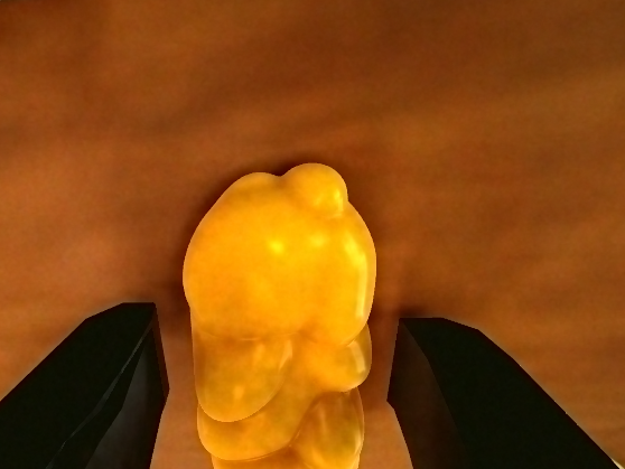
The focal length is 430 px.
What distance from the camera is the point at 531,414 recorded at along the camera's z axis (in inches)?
2.65

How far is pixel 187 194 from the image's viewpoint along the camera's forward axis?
8.4cm

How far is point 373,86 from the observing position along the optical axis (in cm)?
7.8

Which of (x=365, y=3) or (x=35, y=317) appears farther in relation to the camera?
(x=35, y=317)

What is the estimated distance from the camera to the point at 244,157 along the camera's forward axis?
8.2 centimetres

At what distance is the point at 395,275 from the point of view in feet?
0.322

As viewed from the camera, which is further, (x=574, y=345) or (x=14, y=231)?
(x=574, y=345)

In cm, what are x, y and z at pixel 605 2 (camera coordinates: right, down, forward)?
(4.8, -3.9, 7.5)

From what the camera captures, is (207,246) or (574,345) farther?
(574,345)

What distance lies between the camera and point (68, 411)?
0.058m

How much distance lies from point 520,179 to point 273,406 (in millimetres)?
66

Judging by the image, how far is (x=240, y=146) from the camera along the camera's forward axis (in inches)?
3.17

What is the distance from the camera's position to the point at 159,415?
85mm

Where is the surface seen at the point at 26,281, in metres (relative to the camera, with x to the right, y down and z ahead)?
(-0.064, 0.011, 0.091)

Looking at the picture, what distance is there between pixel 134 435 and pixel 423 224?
2.64 inches

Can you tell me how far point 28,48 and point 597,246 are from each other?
0.119 metres

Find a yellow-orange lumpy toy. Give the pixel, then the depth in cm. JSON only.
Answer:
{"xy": [257, 247], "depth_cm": 6.4}

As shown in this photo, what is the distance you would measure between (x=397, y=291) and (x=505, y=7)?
0.059 meters
